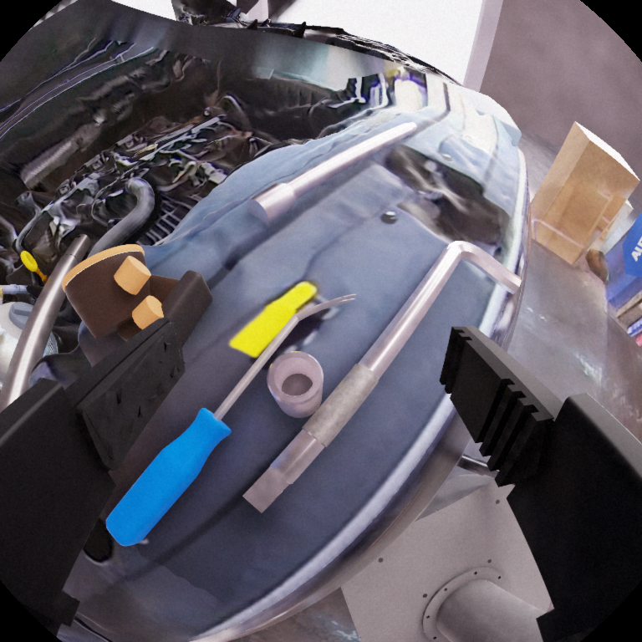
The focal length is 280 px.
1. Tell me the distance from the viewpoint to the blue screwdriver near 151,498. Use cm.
10.5
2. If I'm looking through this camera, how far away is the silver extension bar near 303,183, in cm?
19.6
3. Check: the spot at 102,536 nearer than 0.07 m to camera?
No.
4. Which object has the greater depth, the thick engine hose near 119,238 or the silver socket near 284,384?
thick engine hose
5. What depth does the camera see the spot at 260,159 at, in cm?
28.5
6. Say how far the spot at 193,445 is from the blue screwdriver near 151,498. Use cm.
3.9
